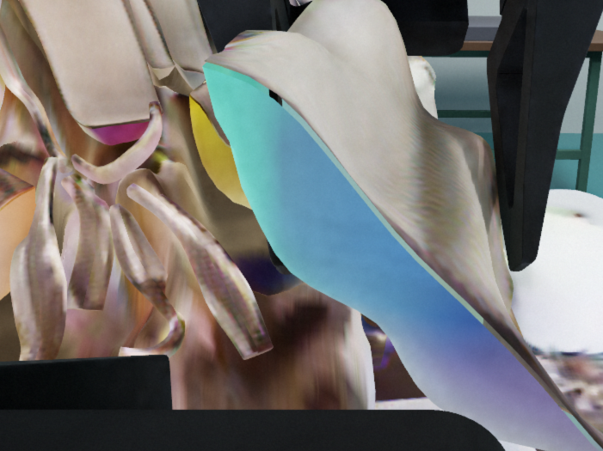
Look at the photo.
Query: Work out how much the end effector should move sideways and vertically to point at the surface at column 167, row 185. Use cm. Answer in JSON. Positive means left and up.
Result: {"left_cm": 10.2, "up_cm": 1.4}
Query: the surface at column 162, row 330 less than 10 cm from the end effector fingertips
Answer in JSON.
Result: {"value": false}
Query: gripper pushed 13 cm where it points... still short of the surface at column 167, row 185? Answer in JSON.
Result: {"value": true}
